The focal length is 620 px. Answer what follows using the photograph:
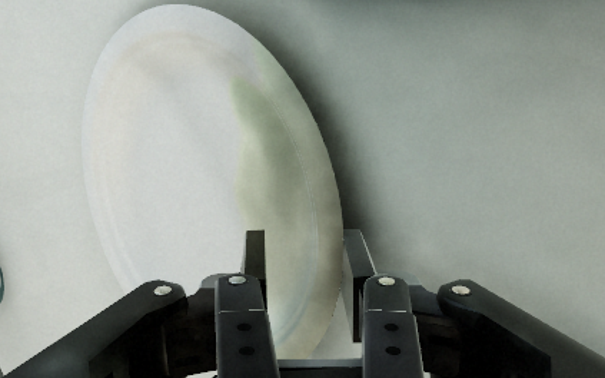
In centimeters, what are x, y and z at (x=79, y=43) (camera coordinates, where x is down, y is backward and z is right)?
(-7.0, -29.2, -10.7)

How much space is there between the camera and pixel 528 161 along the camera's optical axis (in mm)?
168

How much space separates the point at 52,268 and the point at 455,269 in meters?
0.262

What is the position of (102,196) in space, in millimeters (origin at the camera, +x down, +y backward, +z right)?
(3, -288, -94)

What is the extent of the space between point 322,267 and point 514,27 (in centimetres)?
9.4

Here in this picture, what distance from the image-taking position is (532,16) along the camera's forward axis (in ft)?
0.519

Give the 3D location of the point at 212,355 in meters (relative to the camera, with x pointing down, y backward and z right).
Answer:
(0.043, -0.159, -0.023)

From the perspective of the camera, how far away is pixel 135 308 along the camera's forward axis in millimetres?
149

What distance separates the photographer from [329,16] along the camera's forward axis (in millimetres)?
197

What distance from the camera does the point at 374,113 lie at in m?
0.196

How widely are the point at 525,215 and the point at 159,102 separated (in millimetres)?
157

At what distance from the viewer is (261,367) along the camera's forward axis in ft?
0.395

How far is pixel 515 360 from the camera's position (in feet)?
0.461

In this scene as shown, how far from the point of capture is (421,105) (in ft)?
0.605

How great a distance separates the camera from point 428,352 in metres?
0.160

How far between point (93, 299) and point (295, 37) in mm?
207

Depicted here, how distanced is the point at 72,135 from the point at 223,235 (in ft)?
0.378
